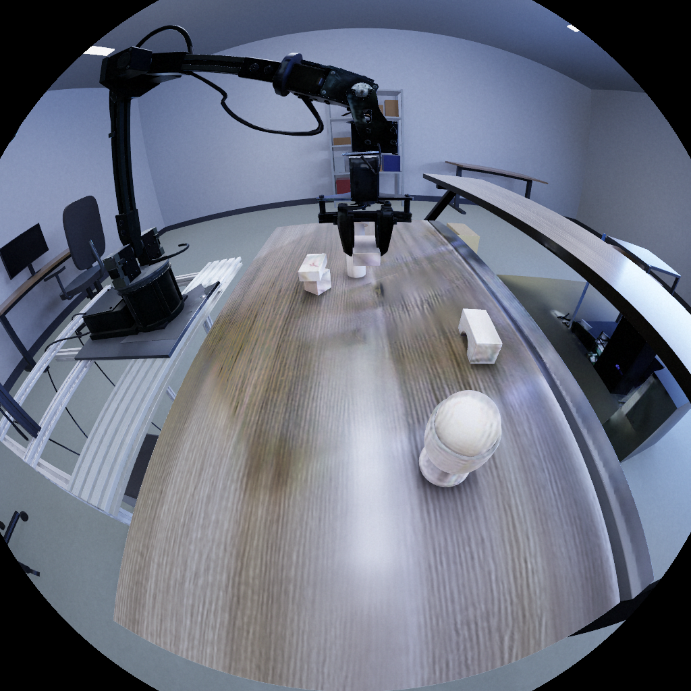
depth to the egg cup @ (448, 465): 142 millimetres.
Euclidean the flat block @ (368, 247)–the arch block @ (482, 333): 151 millimetres.
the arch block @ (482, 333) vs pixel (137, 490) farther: Pixel (137, 490).
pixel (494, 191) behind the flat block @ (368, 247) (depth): 118 millimetres.
